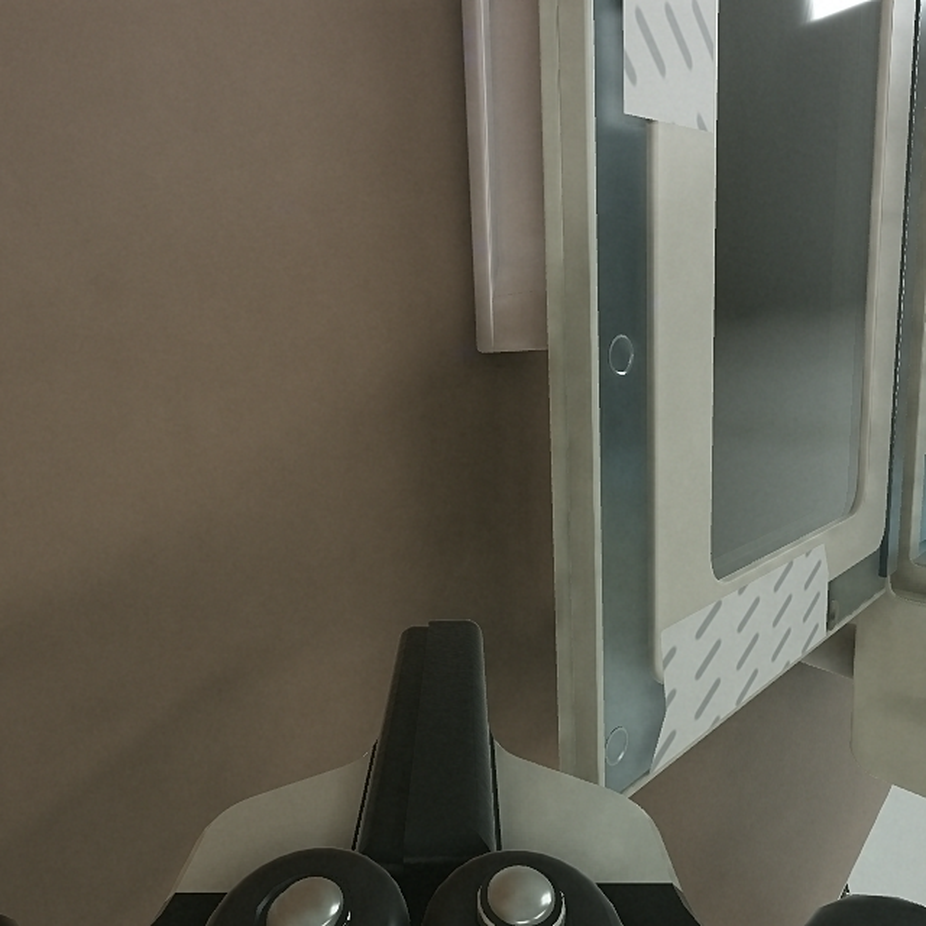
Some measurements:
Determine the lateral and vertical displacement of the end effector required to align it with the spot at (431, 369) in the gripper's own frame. Left 3 mm and up 38 mm
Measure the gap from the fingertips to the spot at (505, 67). Roughly 113 mm
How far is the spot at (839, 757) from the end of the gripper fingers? Roughly 309 mm
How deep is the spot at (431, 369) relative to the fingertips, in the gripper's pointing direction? Roughly 57 mm
